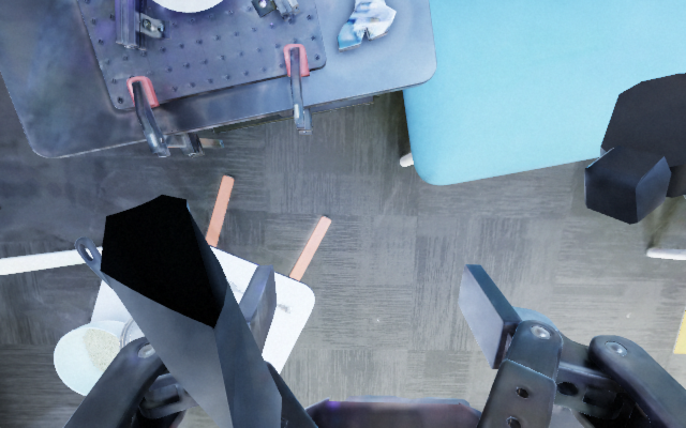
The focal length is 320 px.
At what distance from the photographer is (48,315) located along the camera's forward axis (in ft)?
4.366

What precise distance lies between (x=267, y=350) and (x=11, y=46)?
65.0 centimetres

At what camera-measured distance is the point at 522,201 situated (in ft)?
4.164

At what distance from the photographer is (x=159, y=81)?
1.428 feet

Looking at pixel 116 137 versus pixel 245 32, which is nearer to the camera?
pixel 245 32

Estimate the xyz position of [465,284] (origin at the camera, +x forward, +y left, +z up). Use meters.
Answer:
(0.135, -0.052, -0.030)

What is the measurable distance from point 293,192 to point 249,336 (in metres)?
1.241

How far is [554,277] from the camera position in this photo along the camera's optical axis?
1341mm

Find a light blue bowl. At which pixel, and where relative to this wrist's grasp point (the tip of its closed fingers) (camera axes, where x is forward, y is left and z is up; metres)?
(68, 349), offset (0.465, 0.545, -0.237)

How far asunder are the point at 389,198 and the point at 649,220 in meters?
1.069

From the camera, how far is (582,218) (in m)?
1.289

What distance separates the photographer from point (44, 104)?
450 mm

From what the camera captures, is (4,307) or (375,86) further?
(4,307)

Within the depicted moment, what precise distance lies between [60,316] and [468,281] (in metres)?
1.770

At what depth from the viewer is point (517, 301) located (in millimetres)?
1360

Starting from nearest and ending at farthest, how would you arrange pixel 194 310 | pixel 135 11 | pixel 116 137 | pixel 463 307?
pixel 194 310 → pixel 463 307 → pixel 135 11 → pixel 116 137

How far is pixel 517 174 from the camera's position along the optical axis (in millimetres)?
1246

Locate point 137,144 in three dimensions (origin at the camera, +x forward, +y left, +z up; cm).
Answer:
(119.4, 77.1, 26.0)
